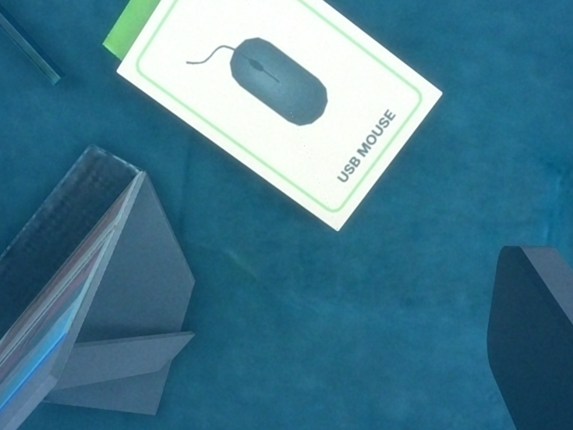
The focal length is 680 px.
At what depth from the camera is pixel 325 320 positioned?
1.264 feet

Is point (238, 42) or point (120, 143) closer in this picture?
point (238, 42)

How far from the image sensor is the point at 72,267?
310mm

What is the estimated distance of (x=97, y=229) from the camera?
340 millimetres

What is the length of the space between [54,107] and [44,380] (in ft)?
0.720

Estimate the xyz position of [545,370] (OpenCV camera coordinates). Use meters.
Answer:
(0.032, 0.019, 0.085)

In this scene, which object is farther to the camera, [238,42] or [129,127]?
[129,127]

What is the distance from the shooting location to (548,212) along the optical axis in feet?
1.205

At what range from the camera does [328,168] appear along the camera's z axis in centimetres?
32.3

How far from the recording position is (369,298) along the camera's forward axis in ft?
1.252

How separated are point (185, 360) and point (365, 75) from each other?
19.4 centimetres

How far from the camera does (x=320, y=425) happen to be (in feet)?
1.319

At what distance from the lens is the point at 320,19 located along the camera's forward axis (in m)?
0.306

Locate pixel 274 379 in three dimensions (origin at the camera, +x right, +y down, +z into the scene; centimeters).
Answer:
(-0.7, 9.6, 39.5)

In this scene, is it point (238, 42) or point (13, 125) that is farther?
point (13, 125)

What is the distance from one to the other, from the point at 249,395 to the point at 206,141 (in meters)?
0.151

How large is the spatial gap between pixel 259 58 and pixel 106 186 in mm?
115
